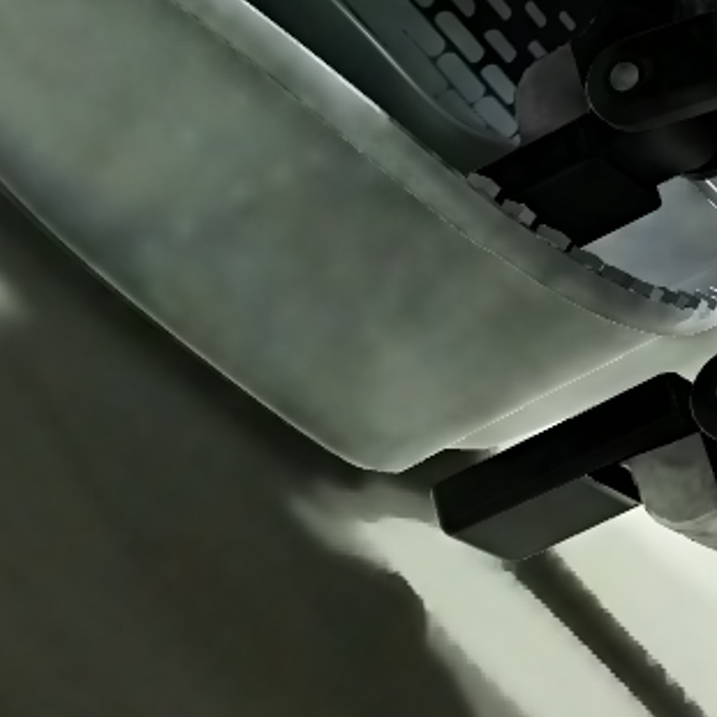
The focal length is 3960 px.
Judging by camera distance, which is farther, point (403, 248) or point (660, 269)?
point (660, 269)

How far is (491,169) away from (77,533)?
4.38 inches

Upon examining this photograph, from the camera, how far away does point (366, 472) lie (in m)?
0.565

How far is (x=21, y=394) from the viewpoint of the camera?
1.508 ft

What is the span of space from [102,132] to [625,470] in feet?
0.278

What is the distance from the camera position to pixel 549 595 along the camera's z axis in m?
0.598

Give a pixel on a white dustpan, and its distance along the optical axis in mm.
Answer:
[84,100], 502 mm

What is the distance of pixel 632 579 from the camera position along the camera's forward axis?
0.656 metres

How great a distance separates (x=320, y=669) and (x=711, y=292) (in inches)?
3.84

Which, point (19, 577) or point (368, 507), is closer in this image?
point (19, 577)

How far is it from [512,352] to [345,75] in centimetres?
6.3

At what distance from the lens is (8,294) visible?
48.7 centimetres

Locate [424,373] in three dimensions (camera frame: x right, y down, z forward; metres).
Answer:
(0.009, 0.002, 0.530)

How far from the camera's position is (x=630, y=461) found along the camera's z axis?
19.94 inches

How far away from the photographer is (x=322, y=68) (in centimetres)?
48.8

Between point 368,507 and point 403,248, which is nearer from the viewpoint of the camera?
point 403,248

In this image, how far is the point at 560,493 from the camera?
514mm

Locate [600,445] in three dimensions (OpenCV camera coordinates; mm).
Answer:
(31, 11, 506)
